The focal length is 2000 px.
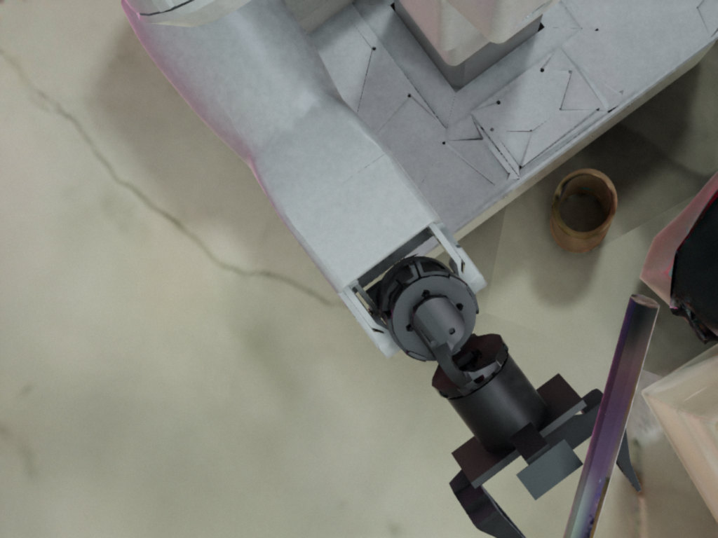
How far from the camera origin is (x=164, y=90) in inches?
97.53

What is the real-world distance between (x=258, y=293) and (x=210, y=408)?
0.152 m

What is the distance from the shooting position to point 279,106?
4.713 feet

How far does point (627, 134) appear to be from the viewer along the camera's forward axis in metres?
2.453

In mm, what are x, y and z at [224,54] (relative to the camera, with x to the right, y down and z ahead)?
(-96, -154, 1437)

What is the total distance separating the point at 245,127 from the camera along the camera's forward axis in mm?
1444

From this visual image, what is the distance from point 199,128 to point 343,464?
450 millimetres

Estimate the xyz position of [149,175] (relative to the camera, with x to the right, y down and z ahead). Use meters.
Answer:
(-0.258, -0.115, 2.473)

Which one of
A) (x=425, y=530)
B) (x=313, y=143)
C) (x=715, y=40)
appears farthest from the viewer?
(x=425, y=530)

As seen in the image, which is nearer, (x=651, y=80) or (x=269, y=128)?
(x=269, y=128)

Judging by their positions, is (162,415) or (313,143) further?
(162,415)

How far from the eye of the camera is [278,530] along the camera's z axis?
2.445 m

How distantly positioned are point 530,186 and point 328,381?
34.4cm

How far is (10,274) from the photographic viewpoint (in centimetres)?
247.3

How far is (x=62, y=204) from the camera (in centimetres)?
247.5

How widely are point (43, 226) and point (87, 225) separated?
0.180ft

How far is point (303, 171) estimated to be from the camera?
1.429 metres
